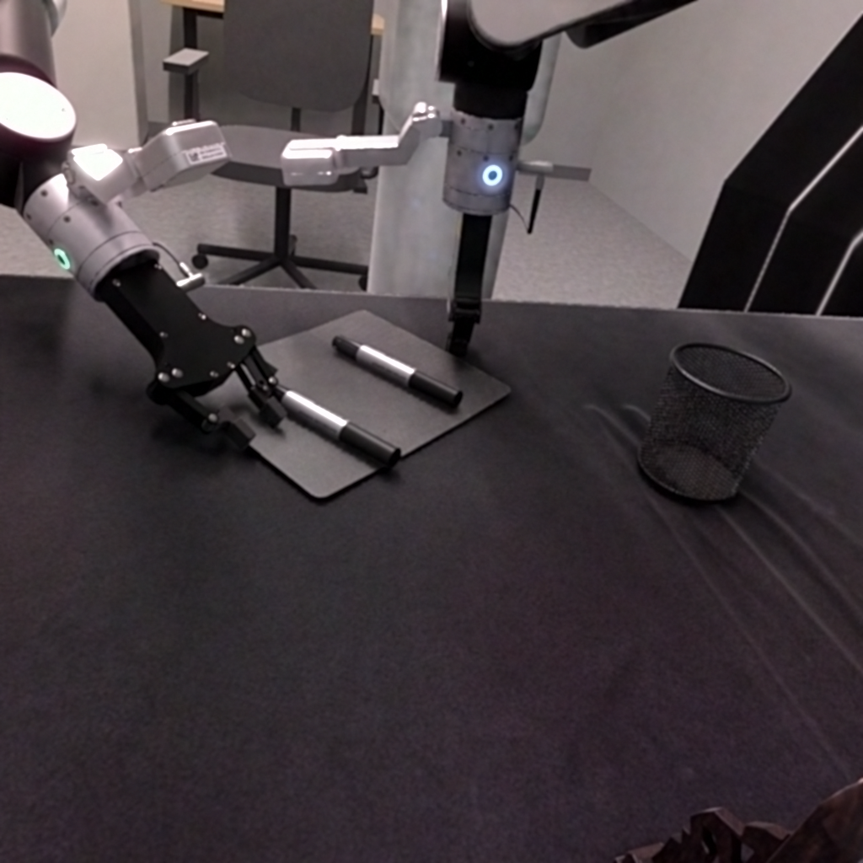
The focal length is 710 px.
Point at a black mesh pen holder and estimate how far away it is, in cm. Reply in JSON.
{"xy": [701, 485], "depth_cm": 56.3}
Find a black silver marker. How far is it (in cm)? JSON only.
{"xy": [399, 370], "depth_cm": 61.2}
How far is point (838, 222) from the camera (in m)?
1.310
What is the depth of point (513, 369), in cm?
69.0
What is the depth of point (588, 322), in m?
0.812
